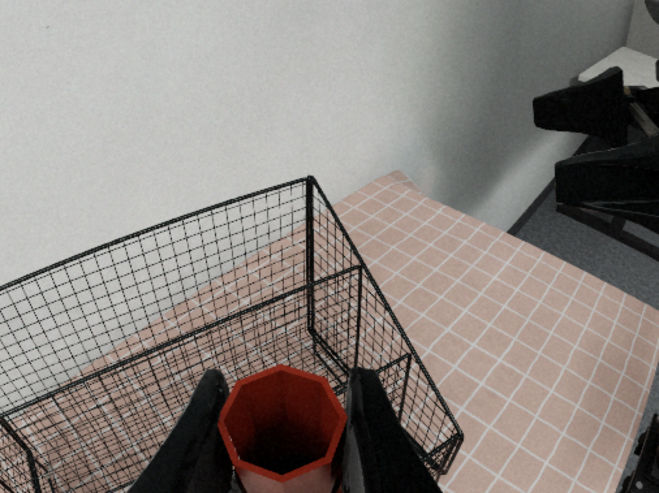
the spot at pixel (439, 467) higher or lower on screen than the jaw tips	lower
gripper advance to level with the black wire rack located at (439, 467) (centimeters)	13.9
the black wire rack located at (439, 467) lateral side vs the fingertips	right
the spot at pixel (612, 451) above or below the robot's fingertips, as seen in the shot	below
